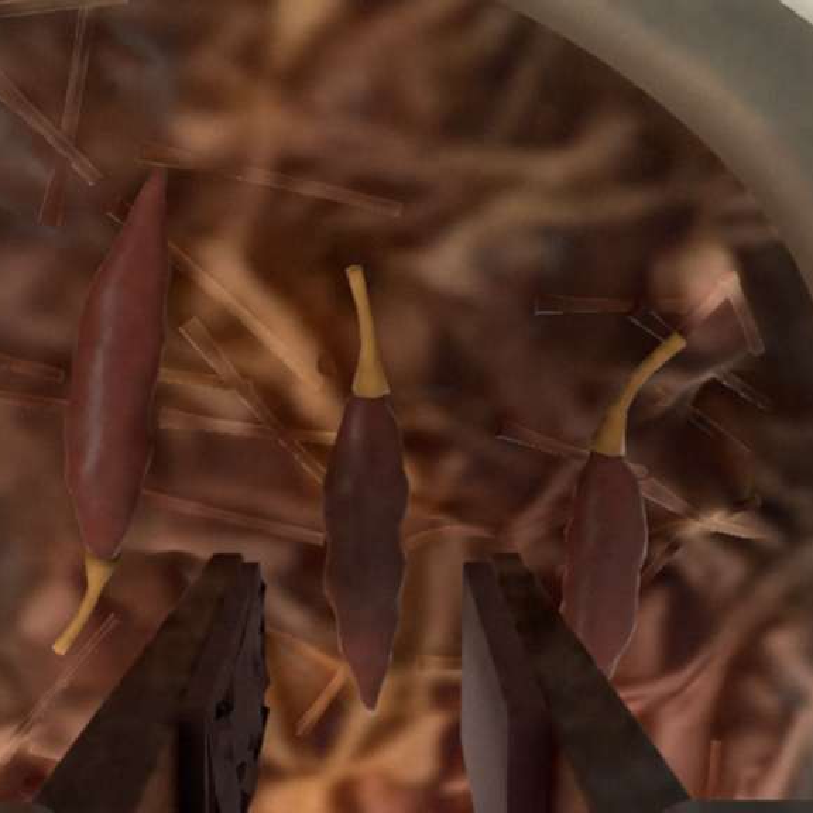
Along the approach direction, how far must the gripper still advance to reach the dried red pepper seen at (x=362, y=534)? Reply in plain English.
About 0.9 cm, forward only.

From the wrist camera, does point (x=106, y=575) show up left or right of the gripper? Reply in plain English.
Confirmed: left.

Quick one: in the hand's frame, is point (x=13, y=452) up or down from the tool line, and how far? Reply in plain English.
Looks like 2.0 cm up.

